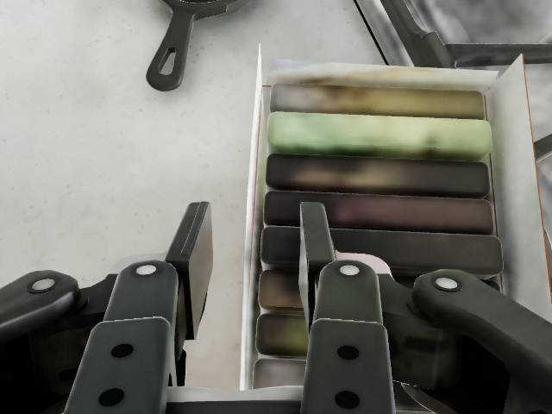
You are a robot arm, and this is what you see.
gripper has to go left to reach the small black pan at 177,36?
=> yep
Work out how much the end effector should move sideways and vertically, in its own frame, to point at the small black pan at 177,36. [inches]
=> left 2.2 inches, up 1.7 inches
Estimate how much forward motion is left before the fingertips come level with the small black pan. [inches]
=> 7.2 inches
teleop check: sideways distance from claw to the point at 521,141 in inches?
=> right 3.4 inches
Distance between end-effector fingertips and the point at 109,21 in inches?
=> 9.7 inches
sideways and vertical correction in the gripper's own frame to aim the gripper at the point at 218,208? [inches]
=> left 1.1 inches, down 2.0 inches
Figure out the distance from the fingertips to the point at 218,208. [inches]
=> 5.6 inches
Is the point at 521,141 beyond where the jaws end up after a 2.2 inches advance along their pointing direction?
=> nope
